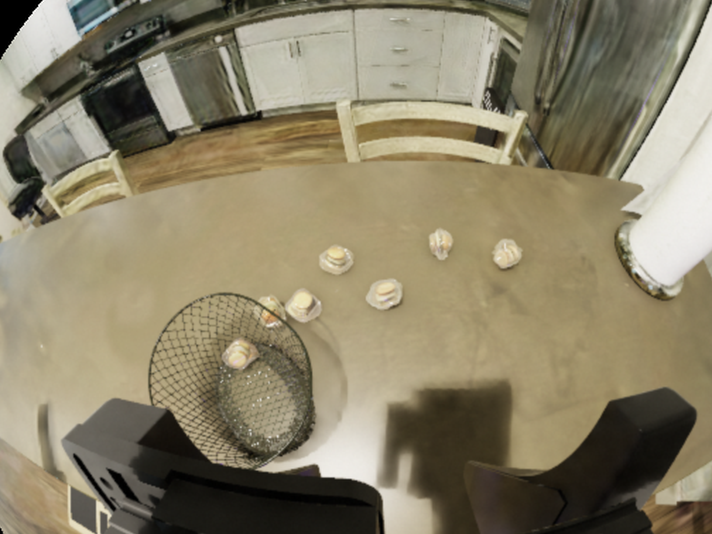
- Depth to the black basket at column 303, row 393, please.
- It's roughly 14.2 inches from the lens.
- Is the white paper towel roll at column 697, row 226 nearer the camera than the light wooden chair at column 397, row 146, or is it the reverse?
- The closer one is the white paper towel roll.
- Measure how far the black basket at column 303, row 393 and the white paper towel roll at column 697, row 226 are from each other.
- That's roughly 24.1 inches.
